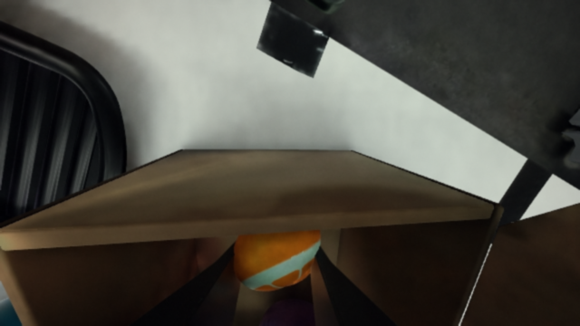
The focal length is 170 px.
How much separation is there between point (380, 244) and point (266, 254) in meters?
0.090

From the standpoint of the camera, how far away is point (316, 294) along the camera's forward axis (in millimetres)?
84

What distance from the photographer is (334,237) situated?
18.8cm

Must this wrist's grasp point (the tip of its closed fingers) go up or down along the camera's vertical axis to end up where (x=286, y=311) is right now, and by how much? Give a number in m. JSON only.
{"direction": "down", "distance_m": 0.088}

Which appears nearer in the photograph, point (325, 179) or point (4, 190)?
point (325, 179)

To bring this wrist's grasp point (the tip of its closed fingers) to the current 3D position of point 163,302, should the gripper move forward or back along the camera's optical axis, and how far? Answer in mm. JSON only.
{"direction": "back", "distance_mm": 51}

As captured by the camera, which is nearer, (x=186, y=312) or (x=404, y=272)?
(x=186, y=312)

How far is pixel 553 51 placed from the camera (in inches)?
40.43

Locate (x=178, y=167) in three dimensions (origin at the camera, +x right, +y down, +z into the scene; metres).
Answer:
(-0.060, 0.003, 0.093)

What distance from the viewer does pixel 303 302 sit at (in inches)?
7.26

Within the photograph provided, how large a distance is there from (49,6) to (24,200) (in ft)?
0.462

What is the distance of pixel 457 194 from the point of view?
0.071 m

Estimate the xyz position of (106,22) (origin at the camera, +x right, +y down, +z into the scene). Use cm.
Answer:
(-12.4, -9.5, 11.7)

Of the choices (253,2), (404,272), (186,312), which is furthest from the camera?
(253,2)

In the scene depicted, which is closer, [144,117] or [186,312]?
[186,312]

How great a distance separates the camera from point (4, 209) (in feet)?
0.441

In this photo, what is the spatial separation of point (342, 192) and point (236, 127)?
0.363 feet

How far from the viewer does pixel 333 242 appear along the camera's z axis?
0.189 m

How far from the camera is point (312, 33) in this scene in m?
0.137

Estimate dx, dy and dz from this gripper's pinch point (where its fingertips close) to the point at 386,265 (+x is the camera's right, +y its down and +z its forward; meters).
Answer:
(0.072, 0.018, 0.007)

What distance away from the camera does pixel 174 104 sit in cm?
13.6

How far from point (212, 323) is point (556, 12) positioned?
1.982m

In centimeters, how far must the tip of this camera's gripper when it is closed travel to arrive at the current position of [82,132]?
16.4

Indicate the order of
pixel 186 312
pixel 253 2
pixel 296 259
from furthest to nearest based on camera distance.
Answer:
pixel 253 2 → pixel 296 259 → pixel 186 312

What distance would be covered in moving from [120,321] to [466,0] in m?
1.545

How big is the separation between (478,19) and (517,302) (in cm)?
149.0

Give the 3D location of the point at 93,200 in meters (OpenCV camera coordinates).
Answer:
(-0.064, 0.012, 0.056)
